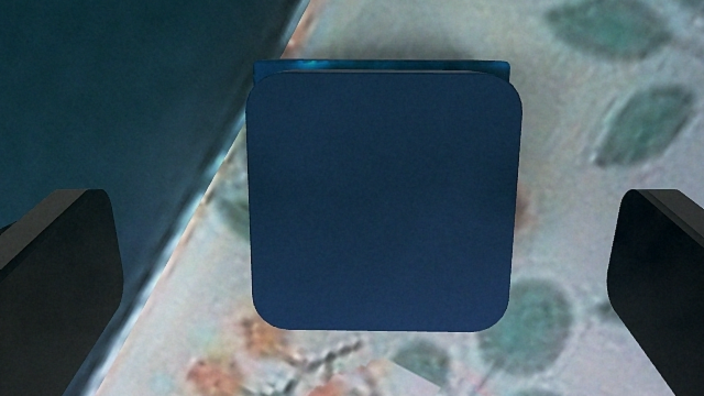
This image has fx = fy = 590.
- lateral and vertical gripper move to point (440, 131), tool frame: right by 1.6 cm, then up by 1.1 cm
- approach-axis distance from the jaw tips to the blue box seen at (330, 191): 2.2 cm
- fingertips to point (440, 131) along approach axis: 2.4 cm
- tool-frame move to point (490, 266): right by 2.8 cm, then down by 1.9 cm, then forward by 1.8 cm
